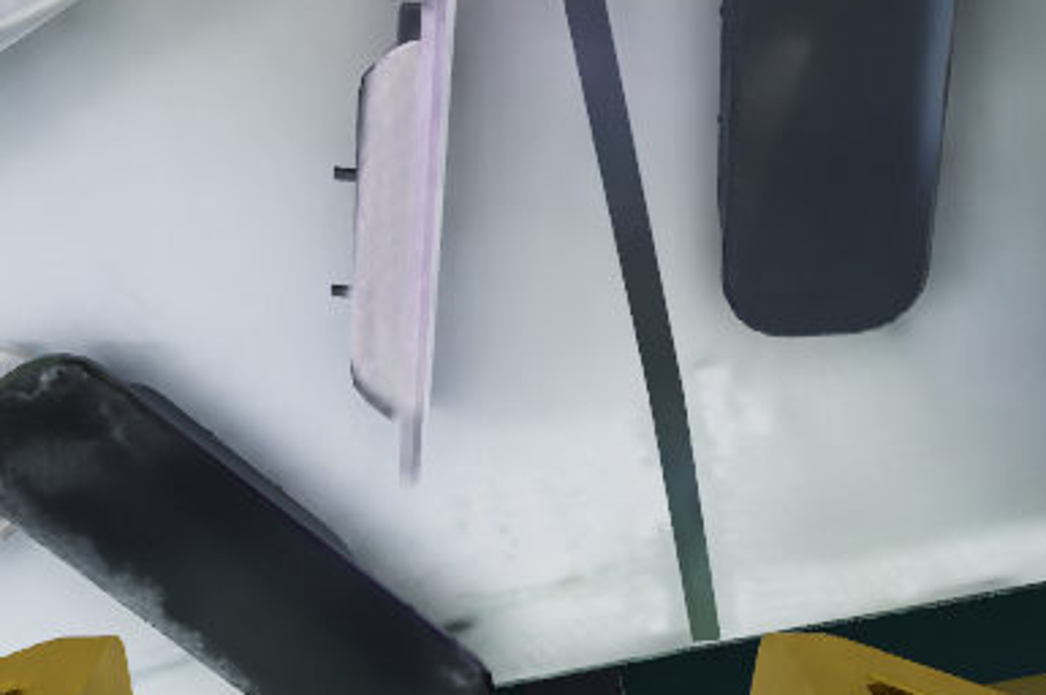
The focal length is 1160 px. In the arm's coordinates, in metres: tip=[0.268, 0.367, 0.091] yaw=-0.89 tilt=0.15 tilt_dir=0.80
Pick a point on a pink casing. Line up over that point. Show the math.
Pink casing: pixel (395, 378)
Spot straight below the gripper: (438, 240)
Error right in the image ≈ -0.006 m
Error up in the image ≈ -0.013 m
Image right, in the arm's axes = (cos(yaw), sin(yaw)) = (cos(-0.89), sin(-0.89)) = (0.629, -0.777)
Image up, in the arm's axes = (-sin(yaw), cos(yaw)) = (0.777, 0.629)
Move = error right × image right + error up × image up = -0.006 × (0.629, -0.777) + (-0.013) × (0.777, 0.629) = (-0.014, -0.004) m
New position = tip + move = (0.268, 0.367) + (-0.014, -0.004) = (0.254, 0.363) m
Distance to move = √((-0.014)² + (-0.004)²) = 0.015 m
Lined up to begin with (within 0.02 m)? 0.015 < 0.02, so yes
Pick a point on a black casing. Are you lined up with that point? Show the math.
Black casing: pixel (338, 663)
Spot straight below the gripper: (438, 240)
Error right in the image ≈ -0.017 m
Error up in the image ≈ -0.075 m
Image right, in the arm's axes = (cos(yaw), sin(yaw)) = (cos(-0.89), sin(-0.89)) = (0.629, -0.777)
Image up, in the arm's axes = (-sin(yaw), cos(yaw)) = (0.777, 0.629)
Move = error right × image right + error up × image up = -0.017 × (0.629, -0.777) + (-0.075) × (0.777, 0.629) = (-0.069, -0.034) m
New position = tip + move = (0.268, 0.367) + (-0.069, -0.034) = (0.199, 0.333) m
Distance to move = √((-0.069)² + (-0.034)²) = 0.077 m
Lined up (within 0.02 m)? 0.077 ≥ 0.02, so no
